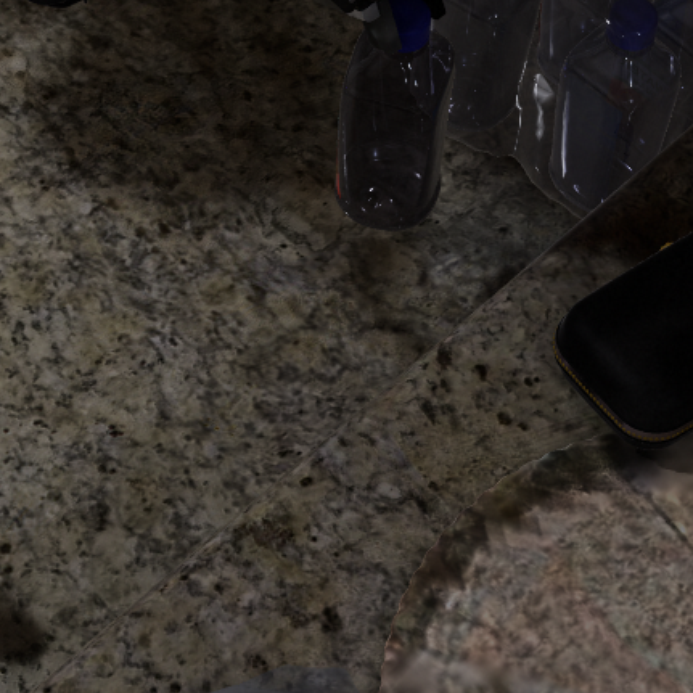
**Question:** In this photo, does the black zip case at column 664, row 365 lie less than 3.9 m from the point the shot was taken from? (yes/no)
**Answer:** Yes

**Question:** Is the spot at column 303, row 537 more than 0.97 m from where the picture was taken? (yes/no)
**Answer:** Yes

**Question:** For this image, determine the depth of the spot at column 97, row 610. Use m. A rough figure will do. Digits only.
**Answer:** 2.0

**Question:** distance from the spot at column 246, row 346 to the black zip case at column 664, row 365 in m? A rough figure will do. Digits only.
**Answer:** 0.3

**Question:** Given the spot at column 566, row 582 and the spot at column 315, row 16, return the one farther from the camera.
**Answer:** spot at column 315, row 16

**Question:** Work out how far the spot at column 77, row 449 is from the spot at column 315, row 16. Use m. A rough figure will do. Digits only.
**Answer:** 0.4

